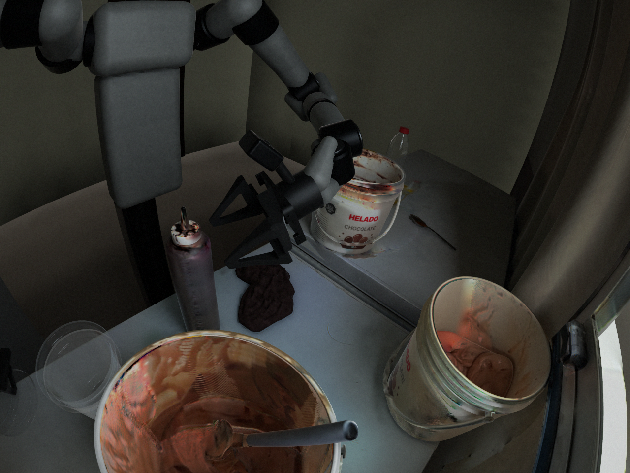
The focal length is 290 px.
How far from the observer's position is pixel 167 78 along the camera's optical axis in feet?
1.442

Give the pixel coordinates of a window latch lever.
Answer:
(565, 342)

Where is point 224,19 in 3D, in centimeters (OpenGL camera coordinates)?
(-16.8, 40.0, -40.7)

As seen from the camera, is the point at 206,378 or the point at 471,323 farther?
the point at 471,323

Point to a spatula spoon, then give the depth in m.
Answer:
(277,439), 0.196 m

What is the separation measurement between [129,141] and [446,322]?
2.127ft

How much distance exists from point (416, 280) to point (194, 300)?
467 mm

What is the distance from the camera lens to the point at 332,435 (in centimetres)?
16.6

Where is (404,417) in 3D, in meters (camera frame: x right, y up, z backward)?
(0.116, -0.232, -0.306)

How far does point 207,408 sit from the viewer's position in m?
0.290

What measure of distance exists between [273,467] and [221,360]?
138 millimetres

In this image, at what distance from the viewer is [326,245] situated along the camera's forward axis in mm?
646

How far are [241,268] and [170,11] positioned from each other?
20.23 inches

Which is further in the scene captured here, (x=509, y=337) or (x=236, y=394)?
(x=509, y=337)

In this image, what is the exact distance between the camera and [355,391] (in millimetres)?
400

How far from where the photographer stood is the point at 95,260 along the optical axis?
1530mm

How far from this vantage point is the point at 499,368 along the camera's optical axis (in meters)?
0.326

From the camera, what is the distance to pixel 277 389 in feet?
0.896

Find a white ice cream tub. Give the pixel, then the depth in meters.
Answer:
(467, 363), 0.364 meters

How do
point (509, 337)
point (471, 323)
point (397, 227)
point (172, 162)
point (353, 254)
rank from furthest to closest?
point (397, 227), point (353, 254), point (172, 162), point (471, 323), point (509, 337)
